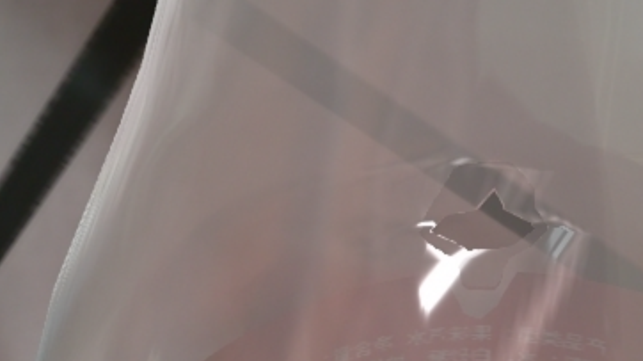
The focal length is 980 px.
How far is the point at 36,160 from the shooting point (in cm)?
8.9

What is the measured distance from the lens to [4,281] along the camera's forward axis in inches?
3.86

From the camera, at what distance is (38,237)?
9.4 centimetres

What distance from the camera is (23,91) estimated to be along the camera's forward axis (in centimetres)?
8.5

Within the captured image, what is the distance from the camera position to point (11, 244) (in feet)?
0.312

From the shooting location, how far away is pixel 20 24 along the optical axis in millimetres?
81

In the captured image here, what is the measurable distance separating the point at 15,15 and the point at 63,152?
0.043 feet

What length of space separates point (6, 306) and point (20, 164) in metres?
0.018

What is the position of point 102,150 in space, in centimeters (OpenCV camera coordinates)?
(-1.9, -0.3, 8.8)

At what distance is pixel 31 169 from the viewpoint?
0.294 feet

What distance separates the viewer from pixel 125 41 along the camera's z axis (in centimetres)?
8.1

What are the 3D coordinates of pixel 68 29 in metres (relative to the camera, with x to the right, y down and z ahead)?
(-0.021, -0.012, 0.081)

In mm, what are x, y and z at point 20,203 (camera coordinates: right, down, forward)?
(-28, 2, 92)

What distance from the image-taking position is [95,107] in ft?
0.280

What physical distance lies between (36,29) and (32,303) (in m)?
0.031
